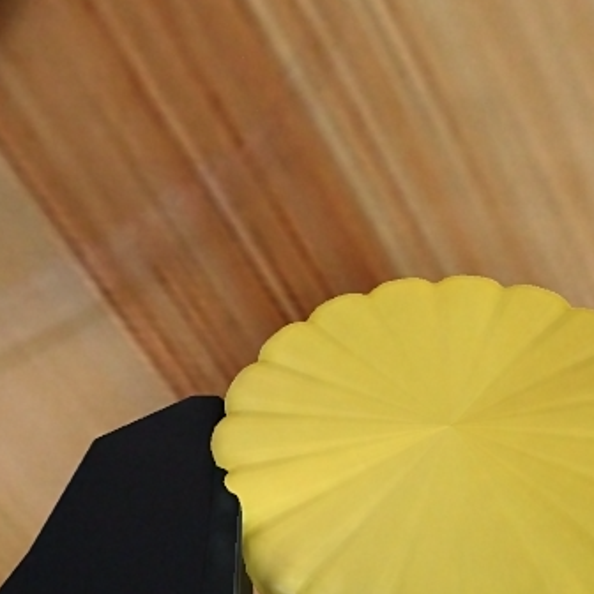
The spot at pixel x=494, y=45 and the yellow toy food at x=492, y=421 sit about 4 centimetres from each other.
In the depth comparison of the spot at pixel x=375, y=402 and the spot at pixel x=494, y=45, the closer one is the spot at pixel x=375, y=402.
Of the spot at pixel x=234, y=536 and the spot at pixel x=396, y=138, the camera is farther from the spot at pixel x=396, y=138.
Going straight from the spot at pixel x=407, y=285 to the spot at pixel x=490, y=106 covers 3 centimetres.
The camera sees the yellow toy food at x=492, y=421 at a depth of 7 centimetres.
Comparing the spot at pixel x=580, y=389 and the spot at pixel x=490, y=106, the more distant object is the spot at pixel x=490, y=106.
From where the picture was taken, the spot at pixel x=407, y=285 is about 8 centimetres away.
